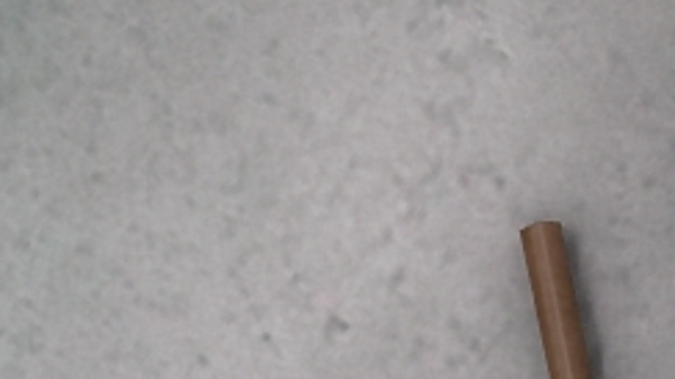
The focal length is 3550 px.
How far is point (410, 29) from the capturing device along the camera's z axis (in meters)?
1.23

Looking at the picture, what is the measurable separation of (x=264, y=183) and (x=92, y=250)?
0.205 ft

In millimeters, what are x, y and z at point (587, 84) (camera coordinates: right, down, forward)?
(86, -36, 1214)

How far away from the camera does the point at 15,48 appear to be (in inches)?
48.66

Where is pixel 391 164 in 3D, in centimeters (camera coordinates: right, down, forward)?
(1.8, -0.8, 121.0)

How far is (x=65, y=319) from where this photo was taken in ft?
3.95

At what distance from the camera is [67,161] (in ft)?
4.00

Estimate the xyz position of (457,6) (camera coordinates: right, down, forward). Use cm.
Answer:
(4.2, -6.3, 122.7)

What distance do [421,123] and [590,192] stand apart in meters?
0.06

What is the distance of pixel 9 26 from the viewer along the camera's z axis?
4.065 ft

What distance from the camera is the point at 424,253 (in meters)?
1.20

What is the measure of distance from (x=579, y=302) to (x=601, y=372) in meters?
0.03

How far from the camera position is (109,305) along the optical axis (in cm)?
120.3

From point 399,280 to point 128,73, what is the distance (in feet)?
0.40

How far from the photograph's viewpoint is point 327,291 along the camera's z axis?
119.8cm

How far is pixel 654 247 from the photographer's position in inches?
46.97
